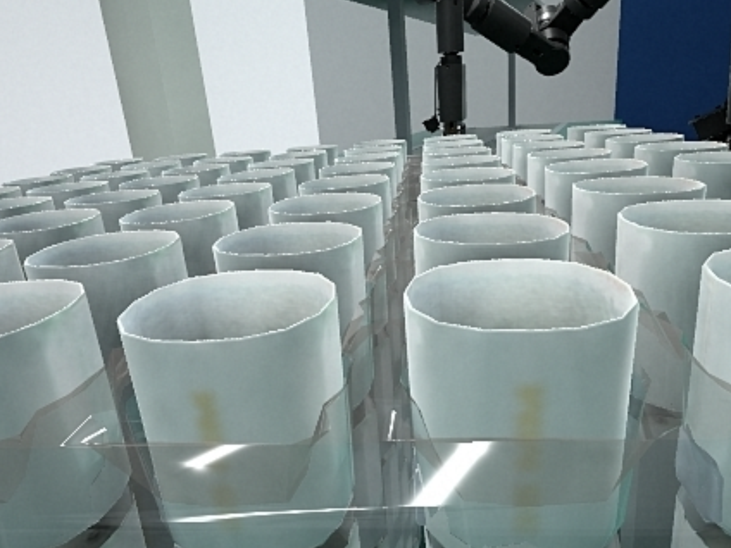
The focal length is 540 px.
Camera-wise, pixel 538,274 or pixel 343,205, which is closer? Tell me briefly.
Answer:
From the camera's viewpoint, the closer of pixel 538,274 and pixel 343,205 is pixel 538,274.
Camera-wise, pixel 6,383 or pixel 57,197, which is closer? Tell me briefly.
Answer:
From the camera's viewpoint, the closer of pixel 6,383 and pixel 57,197 is pixel 6,383.
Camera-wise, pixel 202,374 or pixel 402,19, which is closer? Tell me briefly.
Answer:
From the camera's viewpoint, the closer of pixel 202,374 and pixel 402,19 is pixel 202,374.
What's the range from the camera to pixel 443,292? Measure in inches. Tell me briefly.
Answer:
Measured from the camera, pixel 443,292 is 3.3 inches away.
